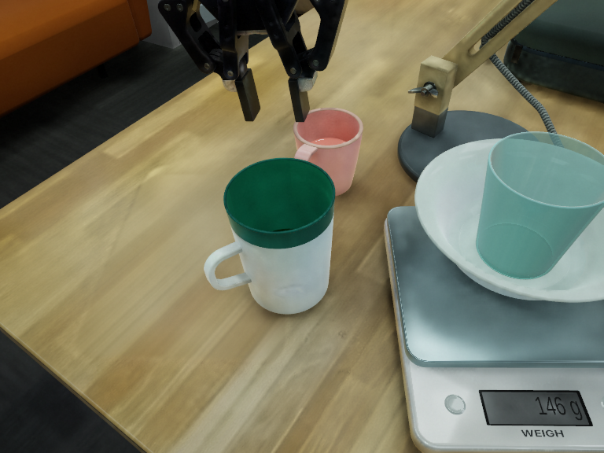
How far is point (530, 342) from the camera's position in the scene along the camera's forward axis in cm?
30.4

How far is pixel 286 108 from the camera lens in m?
0.561

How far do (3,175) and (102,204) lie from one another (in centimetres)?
150.1

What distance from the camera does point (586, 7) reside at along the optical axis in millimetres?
546

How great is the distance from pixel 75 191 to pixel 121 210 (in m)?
0.064

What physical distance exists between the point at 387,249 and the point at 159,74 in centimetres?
203.1

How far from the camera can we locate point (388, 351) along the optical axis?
1.090 feet

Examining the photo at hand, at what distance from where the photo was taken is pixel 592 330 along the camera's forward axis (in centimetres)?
30.8

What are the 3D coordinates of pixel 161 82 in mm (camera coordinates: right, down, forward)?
(-636, -654, 2079)

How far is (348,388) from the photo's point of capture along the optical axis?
0.314m

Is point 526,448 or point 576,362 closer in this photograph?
point 526,448

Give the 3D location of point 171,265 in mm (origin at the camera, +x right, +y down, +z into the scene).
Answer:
(-113, 34, 397)

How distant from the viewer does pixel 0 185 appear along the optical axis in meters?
1.620

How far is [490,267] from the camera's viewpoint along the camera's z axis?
342mm

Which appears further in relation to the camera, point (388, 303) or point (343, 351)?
point (388, 303)

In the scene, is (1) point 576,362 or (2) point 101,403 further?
(2) point 101,403

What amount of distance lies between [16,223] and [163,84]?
1776 mm
